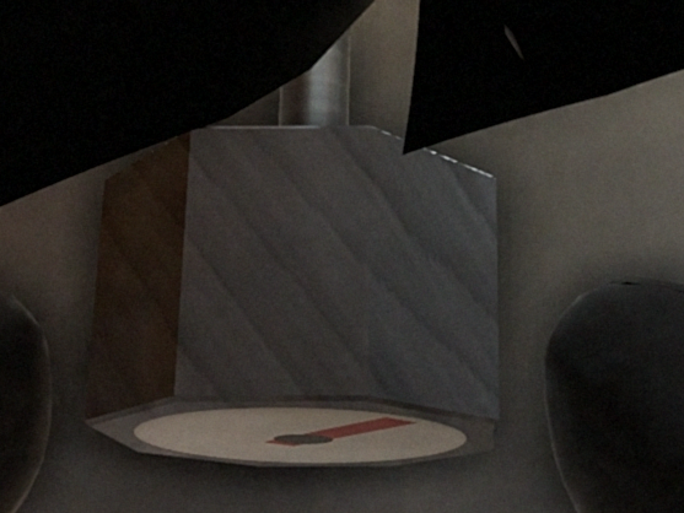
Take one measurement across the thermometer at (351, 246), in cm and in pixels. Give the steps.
Real span ≈ 2.5 cm
Endpoints: (99, 246), (497, 246)
Span in pixels = 497 − 99 = 398 px
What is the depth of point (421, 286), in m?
0.06
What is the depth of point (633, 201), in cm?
8.9
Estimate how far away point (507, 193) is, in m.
0.09
